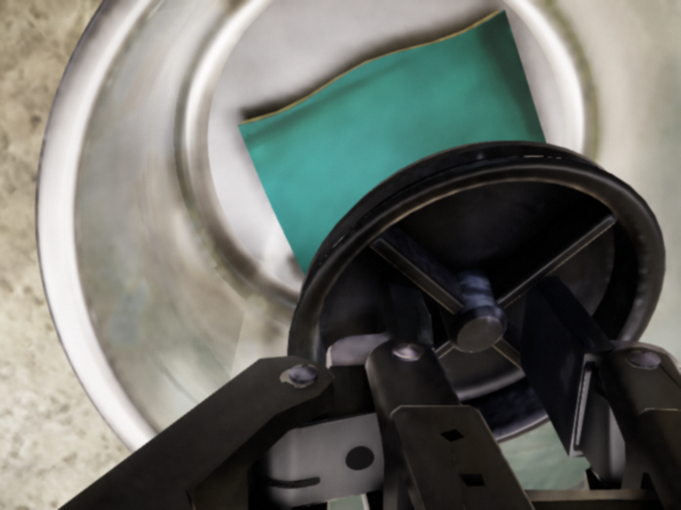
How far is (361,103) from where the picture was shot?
0.310 m

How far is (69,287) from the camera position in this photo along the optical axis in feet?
0.664

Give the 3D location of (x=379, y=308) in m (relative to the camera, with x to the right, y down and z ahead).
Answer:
(0.008, 0.011, 0.167)

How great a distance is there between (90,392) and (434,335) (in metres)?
0.099

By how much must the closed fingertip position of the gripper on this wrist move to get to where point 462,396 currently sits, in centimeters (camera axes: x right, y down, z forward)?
(0.3, 2.2, 2.4)

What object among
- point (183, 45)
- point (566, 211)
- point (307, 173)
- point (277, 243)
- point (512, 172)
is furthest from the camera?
point (277, 243)

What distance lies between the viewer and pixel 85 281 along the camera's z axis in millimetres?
206

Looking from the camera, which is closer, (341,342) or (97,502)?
(97,502)

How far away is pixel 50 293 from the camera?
7.96 inches

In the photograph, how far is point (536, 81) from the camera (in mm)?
323

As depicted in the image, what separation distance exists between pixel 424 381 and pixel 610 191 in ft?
0.191

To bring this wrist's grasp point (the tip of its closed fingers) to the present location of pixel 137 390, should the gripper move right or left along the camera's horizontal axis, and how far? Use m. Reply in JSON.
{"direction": "left", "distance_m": 0.086}

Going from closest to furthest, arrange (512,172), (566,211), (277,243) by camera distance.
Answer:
(512,172), (566,211), (277,243)

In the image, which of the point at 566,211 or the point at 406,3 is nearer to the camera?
the point at 566,211

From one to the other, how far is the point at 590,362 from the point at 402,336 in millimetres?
33

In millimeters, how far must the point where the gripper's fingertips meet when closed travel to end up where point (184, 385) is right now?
112

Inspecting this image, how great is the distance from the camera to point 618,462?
0.129 metres

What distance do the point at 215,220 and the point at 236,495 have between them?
0.241 metres

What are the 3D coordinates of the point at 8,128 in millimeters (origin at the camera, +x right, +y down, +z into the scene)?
(-137, -52, 323)

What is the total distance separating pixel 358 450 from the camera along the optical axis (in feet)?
0.406

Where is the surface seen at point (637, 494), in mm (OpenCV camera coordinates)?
(38, 31, 100)

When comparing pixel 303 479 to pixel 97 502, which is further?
pixel 303 479

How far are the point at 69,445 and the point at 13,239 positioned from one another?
0.106 m

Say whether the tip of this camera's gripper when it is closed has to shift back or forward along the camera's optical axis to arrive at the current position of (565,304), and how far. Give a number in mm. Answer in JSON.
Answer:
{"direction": "back", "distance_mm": 19}

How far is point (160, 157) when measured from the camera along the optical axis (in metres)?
0.303

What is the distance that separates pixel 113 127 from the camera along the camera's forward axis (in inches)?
8.47

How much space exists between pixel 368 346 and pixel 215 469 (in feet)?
0.164
